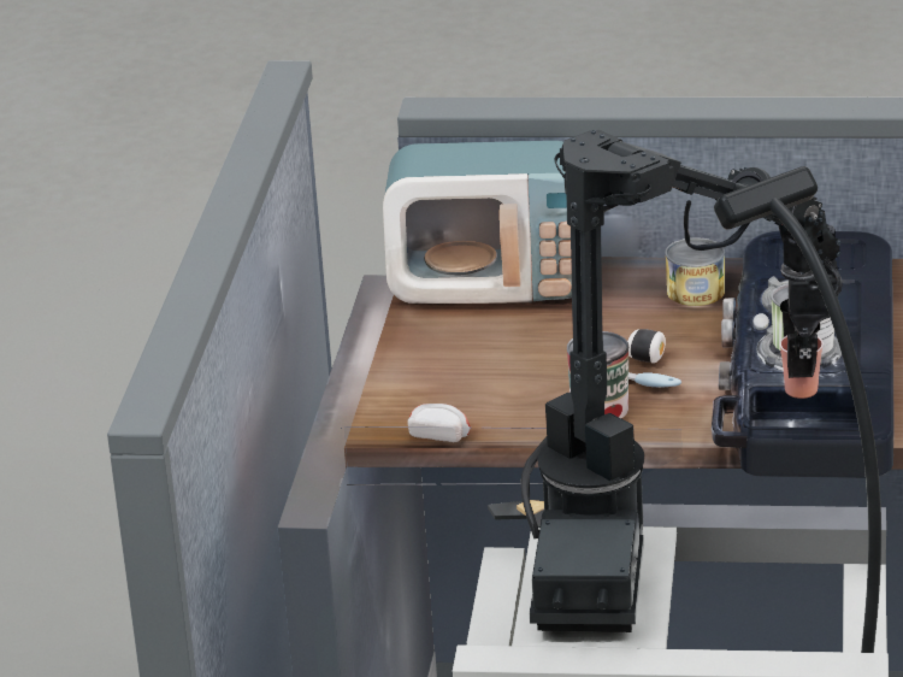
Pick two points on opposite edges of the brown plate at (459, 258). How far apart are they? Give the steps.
True size ≈ 7.9 cm
Opposite edges: (424, 258), (496, 258)
Apparent size = 496 - 424 = 72 px
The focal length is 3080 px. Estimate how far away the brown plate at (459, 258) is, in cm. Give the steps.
Distance from the camera = focal length * true size / apparent size = 3080 * 7.9 / 72 = 337.9 cm
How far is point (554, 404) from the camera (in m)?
2.87
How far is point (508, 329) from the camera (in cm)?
330.1
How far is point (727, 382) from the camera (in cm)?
313.7
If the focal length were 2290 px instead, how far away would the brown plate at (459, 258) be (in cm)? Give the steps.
Distance from the camera = focal length * true size / apparent size = 2290 * 7.9 / 72 = 251.3 cm
